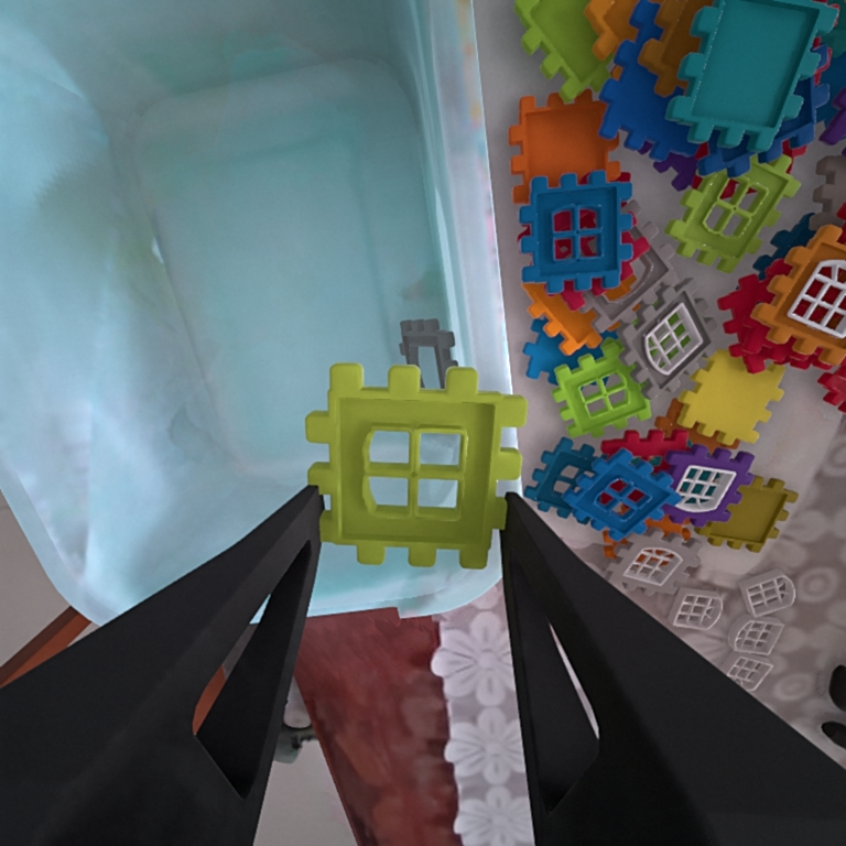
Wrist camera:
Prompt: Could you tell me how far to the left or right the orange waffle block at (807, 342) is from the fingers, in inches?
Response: right by 7.6

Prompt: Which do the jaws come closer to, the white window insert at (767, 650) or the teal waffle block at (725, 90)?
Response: teal waffle block

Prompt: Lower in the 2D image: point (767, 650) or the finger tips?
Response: point (767, 650)

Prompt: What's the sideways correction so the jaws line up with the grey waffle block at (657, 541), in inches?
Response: right by 6.1

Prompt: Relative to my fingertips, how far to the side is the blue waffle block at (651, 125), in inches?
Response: right by 4.2

